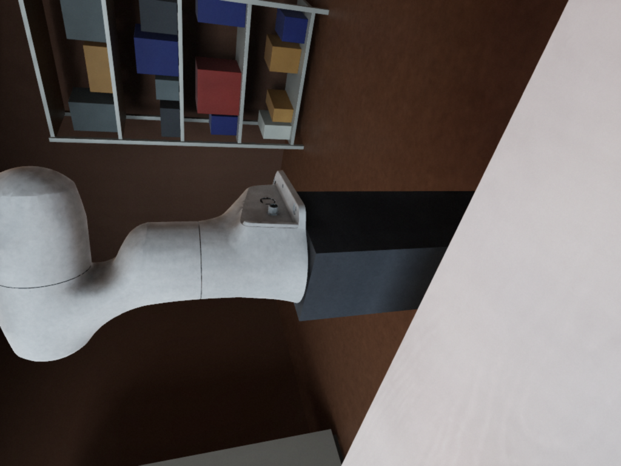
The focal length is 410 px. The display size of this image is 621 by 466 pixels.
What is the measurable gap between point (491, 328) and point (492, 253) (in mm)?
61

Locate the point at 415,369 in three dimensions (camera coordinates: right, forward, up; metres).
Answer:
(0.112, 0.443, -0.146)

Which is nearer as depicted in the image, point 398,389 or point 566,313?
point 566,313

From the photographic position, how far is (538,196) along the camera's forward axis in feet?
0.94

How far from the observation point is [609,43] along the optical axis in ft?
0.77

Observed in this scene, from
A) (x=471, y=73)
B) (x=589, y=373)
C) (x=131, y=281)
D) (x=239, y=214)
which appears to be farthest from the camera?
(x=471, y=73)

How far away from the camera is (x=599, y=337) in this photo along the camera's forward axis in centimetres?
24.7

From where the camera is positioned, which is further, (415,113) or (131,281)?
(415,113)

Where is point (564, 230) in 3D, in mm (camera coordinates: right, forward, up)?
(164, 267, 1)

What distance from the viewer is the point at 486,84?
54.48 inches

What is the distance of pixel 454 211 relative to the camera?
26.66 inches

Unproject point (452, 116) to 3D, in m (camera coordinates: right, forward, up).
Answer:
(0.533, 1.558, 0.437)

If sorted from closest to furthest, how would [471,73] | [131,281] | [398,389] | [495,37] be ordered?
[398,389]
[131,281]
[495,37]
[471,73]

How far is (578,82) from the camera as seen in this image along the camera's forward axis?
25.4 centimetres

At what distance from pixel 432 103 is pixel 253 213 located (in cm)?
132.6

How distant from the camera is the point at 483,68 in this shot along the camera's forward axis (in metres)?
1.39

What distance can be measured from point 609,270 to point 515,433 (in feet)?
0.49

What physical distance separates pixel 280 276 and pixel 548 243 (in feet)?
1.16

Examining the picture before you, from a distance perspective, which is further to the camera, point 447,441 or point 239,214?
point 239,214

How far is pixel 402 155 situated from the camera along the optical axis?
1901 mm

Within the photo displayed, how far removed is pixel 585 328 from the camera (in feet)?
0.84

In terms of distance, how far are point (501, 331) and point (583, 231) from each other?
10.4cm

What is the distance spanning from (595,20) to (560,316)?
182 mm
